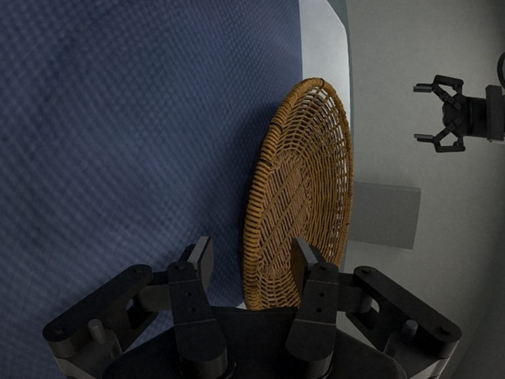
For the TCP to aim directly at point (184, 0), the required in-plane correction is 4.7 cm left and 16.8 cm up.
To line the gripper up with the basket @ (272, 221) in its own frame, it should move 2.2 cm right and 1.6 cm down.
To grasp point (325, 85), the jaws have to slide right.
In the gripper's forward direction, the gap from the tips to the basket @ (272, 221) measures 11.3 cm.
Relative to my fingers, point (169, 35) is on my left.
